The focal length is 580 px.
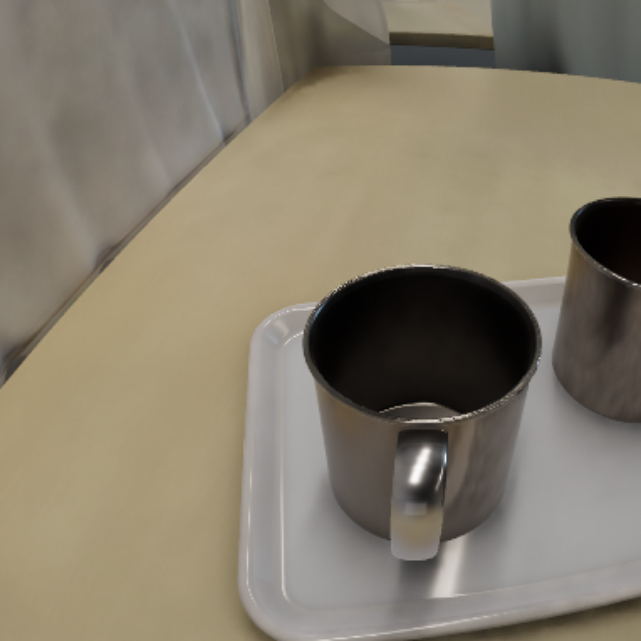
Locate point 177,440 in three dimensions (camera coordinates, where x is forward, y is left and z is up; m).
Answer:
(0.279, 0.071, -0.059)

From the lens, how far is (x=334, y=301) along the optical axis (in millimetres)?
220

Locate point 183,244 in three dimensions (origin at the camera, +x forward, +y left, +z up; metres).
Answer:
(0.432, 0.103, 0.058)

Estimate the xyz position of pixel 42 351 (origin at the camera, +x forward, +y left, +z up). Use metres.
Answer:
(0.348, 0.180, -0.019)

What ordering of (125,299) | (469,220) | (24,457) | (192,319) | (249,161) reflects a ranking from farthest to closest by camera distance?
(249,161)
(469,220)
(125,299)
(192,319)
(24,457)

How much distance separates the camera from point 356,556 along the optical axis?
0.22 metres

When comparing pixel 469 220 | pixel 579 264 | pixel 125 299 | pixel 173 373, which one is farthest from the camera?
pixel 469 220

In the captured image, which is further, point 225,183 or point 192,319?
point 225,183

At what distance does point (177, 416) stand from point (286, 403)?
0.190ft

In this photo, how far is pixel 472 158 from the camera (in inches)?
19.72

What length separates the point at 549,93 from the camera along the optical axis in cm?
64.5

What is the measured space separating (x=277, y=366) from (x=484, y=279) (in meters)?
0.13

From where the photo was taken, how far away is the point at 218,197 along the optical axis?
48.9 centimetres

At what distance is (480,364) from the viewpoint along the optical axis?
242mm

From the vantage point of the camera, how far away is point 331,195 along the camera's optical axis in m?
0.47

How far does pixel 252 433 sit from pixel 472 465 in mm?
111

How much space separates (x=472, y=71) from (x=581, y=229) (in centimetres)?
56.6

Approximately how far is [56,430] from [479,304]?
0.23m

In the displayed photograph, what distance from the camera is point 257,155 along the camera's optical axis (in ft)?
1.82

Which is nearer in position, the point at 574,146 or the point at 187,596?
the point at 187,596

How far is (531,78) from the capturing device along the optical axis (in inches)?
27.50

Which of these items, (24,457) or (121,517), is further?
(24,457)

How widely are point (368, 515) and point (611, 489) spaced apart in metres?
0.11
